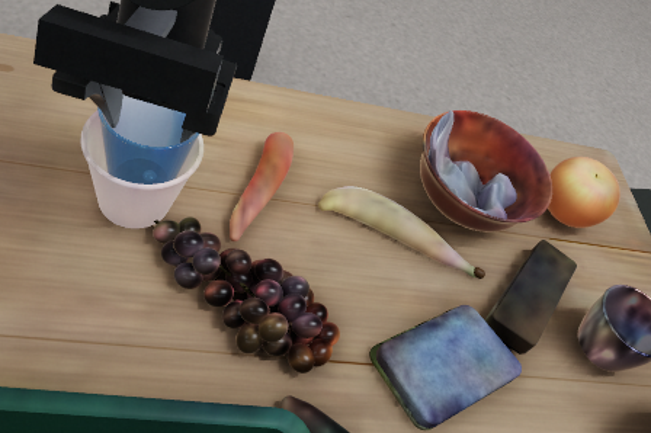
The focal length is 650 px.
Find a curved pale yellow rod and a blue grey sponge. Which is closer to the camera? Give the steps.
Curved pale yellow rod: pixel (381, 207), depth: about 62.8 cm
Blue grey sponge: pixel (465, 353), depth: about 56.0 cm
Depths: 56.0 < 62.8
Answer: blue grey sponge
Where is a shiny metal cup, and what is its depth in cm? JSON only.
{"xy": [608, 329], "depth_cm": 58.4}
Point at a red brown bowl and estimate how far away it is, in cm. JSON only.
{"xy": [474, 130], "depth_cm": 72.0}
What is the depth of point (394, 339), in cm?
54.6
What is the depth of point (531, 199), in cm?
68.3
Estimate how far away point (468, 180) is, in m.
0.700
